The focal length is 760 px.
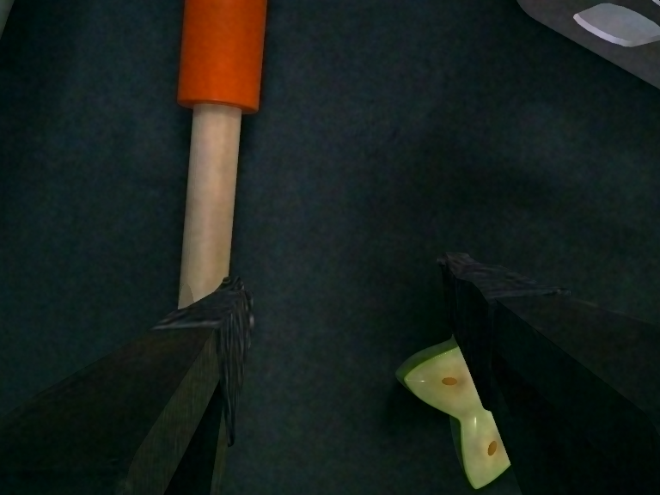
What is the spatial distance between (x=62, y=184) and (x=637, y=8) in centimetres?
14.0

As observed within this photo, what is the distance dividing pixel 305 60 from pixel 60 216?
0.07m

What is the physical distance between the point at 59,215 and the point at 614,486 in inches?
5.71

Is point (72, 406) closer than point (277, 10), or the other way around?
point (72, 406)

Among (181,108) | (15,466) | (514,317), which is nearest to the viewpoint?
(15,466)

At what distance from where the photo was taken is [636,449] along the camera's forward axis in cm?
8.1

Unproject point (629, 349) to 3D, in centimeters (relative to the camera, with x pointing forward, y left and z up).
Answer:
(9.5, -3.8, -1.3)

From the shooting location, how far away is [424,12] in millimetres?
201

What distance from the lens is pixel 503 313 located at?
0.391 feet

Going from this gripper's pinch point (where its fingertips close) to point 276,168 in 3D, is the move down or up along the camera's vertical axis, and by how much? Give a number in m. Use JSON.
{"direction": "up", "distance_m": 0.027}

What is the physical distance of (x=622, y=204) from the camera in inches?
8.18

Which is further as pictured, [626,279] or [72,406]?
[626,279]

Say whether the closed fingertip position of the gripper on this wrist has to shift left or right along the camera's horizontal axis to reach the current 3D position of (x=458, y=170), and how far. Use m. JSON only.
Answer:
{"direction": "right", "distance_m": 0.032}

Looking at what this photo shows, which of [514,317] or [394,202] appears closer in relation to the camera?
[514,317]

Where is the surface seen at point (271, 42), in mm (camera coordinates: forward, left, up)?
(197, 15, 54)

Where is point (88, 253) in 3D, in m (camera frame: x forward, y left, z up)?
(0.195, 0.062, -0.001)

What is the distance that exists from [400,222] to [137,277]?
2.78 inches

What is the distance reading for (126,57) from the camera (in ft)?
0.64

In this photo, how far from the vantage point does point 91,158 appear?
0.19 metres

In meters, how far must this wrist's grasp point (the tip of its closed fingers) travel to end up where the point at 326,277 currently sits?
0.05

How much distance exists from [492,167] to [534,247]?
0.03 m

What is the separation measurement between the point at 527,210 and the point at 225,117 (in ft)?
0.28

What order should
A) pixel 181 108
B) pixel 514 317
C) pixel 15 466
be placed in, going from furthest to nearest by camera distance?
pixel 181 108, pixel 514 317, pixel 15 466

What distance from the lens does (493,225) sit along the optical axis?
204mm

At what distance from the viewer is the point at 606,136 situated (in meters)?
0.21

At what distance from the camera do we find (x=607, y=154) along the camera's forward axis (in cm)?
20.7

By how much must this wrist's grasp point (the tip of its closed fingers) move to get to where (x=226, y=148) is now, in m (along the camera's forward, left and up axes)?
(0.032, 0.028, 0.030)
